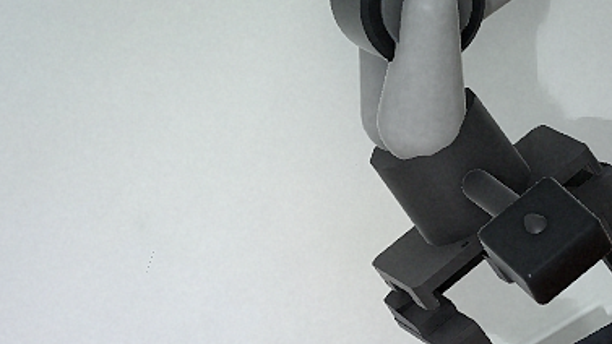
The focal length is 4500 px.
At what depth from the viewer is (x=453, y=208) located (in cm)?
198.9

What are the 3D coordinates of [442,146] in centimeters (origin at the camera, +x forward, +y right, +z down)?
(197.8, 6.0, -1.1)

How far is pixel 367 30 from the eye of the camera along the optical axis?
1965 millimetres

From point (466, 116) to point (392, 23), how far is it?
57 mm

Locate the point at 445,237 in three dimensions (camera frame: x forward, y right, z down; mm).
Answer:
(2000, 62, 29)

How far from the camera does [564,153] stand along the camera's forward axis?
6.586 ft

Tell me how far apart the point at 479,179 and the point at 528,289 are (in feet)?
0.237

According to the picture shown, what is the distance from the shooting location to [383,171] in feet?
6.543

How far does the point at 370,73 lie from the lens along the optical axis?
6.575 ft

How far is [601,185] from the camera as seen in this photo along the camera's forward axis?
2001 millimetres

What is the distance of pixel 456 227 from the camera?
1994mm

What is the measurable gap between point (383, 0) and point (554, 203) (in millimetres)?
117

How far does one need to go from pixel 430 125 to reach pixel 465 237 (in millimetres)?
57

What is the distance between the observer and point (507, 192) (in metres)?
1.958

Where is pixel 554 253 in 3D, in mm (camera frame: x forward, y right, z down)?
(1916, 106, 35)

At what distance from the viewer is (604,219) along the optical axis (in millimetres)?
2005

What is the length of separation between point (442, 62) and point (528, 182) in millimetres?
79

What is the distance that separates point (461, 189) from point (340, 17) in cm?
9.4
